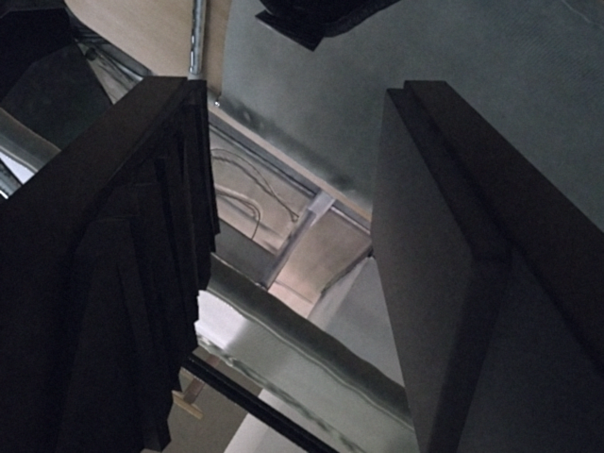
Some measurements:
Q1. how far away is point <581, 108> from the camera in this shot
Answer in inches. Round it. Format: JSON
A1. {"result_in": 10}

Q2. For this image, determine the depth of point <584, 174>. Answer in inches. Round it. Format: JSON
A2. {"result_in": 11}

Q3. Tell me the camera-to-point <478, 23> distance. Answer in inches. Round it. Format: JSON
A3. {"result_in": 10}

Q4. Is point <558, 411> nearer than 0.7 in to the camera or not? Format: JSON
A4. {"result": false}

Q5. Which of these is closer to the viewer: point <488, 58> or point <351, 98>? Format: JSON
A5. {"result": "point <488, 58>"}

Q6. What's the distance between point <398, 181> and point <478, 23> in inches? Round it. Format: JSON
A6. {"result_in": 9}

